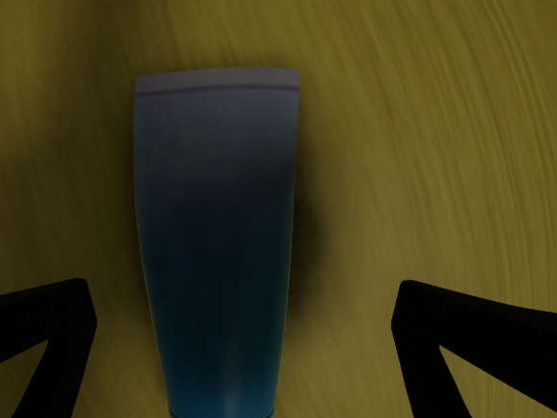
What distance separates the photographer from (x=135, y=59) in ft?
0.345

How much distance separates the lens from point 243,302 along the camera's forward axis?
0.090 meters

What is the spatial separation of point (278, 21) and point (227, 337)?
10.3 centimetres

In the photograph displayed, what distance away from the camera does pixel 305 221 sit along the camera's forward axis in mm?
115

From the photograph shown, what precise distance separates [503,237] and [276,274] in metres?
0.097

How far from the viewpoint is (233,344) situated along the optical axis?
0.087 meters

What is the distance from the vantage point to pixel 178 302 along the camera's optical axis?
88mm

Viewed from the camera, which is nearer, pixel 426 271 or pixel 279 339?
pixel 279 339

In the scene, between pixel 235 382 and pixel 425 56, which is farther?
pixel 425 56

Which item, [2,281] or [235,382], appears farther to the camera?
[2,281]

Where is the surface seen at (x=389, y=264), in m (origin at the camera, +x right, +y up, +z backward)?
(0.040, -0.020, -0.118)

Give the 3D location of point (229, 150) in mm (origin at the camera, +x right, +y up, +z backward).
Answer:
(-14, 17, -96)

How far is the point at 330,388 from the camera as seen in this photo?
4.82 inches

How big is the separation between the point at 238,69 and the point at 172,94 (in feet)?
0.073

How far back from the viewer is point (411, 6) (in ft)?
0.358

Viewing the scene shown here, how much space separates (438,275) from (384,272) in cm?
2.4

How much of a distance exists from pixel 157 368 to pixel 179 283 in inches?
2.14

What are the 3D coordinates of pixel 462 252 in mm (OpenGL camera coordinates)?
(72, -18, -120)

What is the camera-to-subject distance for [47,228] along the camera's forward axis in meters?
0.109

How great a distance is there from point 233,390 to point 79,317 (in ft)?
0.151

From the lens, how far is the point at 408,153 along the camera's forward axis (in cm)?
11.5
